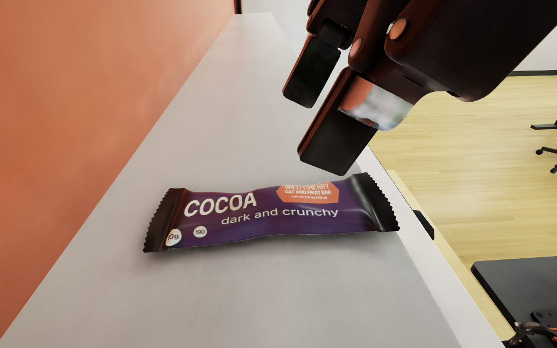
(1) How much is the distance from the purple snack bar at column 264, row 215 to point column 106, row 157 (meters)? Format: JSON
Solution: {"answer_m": 0.141}
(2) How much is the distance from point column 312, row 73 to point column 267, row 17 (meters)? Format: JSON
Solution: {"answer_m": 1.206}
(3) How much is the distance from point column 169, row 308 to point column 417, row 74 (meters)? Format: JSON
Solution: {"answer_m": 0.139}
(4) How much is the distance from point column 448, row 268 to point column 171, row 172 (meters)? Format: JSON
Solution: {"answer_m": 0.791}
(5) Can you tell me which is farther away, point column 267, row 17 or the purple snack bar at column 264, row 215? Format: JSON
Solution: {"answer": "point column 267, row 17"}
